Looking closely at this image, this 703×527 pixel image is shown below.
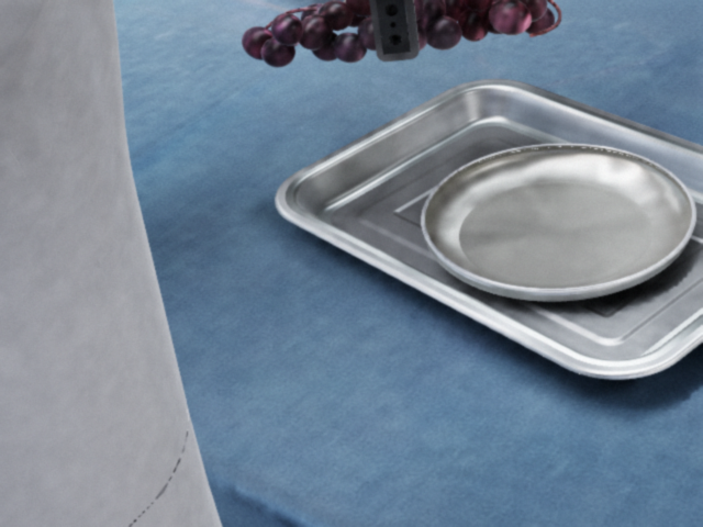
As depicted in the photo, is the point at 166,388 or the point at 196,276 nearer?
the point at 166,388

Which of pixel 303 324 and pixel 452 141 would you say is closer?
pixel 303 324

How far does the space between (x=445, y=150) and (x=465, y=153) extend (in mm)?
13

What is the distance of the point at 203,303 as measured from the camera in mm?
660

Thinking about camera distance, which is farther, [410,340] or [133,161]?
[133,161]

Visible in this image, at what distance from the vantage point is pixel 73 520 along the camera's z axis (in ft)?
1.032

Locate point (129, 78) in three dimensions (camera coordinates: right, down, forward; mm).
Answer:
(-151, -125, 887)

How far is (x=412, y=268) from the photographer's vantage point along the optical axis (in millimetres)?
632

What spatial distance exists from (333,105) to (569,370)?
0.298 meters

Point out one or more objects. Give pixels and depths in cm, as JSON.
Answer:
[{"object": "round plate", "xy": [567, 224], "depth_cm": 67.6}]

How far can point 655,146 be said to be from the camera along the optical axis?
706 millimetres

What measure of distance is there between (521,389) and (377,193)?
0.184m

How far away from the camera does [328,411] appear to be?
0.582m

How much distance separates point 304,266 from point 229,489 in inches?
6.15

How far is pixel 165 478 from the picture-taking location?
340mm

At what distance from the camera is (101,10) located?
25.4 centimetres

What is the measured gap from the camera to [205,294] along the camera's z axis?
0.667 meters

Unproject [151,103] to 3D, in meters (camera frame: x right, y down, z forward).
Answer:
(-0.130, -0.104, 0.852)
